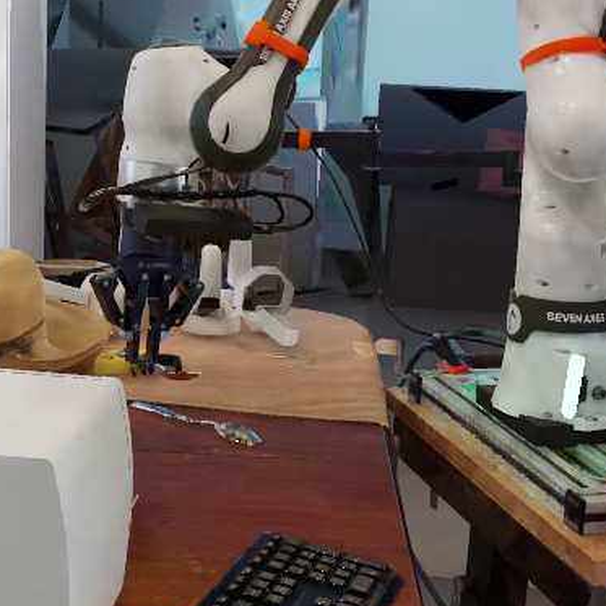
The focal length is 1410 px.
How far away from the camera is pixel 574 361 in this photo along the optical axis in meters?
1.596

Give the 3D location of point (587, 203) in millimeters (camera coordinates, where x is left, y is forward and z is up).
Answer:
(-326, 1623, 114)

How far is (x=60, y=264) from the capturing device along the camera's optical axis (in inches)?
90.03

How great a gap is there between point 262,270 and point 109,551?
1.093 meters

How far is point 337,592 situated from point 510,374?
498 millimetres

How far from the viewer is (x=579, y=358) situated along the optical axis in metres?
1.595

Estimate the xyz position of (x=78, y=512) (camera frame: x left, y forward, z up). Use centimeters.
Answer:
(15.7, 99.1, -14.7)

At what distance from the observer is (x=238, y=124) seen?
1.455 m

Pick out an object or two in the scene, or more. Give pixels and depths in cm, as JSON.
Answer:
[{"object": "controller", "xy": [283, 327], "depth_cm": 209.6}]

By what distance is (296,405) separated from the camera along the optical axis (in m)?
1.815

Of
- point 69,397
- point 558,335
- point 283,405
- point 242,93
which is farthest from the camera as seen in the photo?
point 283,405

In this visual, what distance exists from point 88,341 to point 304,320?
418 millimetres

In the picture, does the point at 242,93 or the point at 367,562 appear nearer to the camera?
the point at 367,562

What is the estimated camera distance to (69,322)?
205.9cm

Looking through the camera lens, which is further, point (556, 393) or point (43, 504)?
point (556, 393)

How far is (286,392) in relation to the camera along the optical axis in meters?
1.872

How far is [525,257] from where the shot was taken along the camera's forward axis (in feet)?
5.319

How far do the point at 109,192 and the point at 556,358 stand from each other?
0.535 meters
